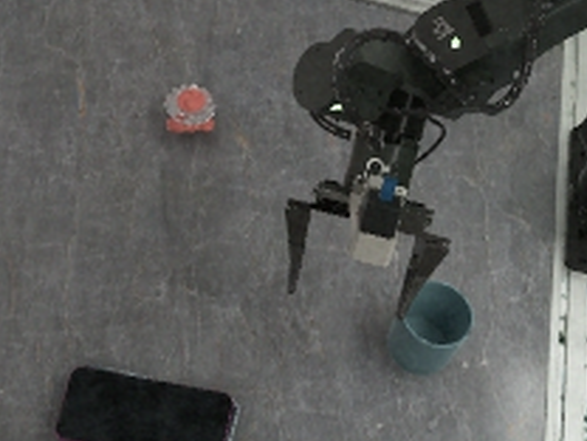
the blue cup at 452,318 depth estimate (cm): 107.3
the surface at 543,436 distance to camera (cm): 105.5
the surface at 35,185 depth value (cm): 112.2
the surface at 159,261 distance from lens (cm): 109.6
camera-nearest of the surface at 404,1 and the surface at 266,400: surface at 266,400
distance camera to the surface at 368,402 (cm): 104.7
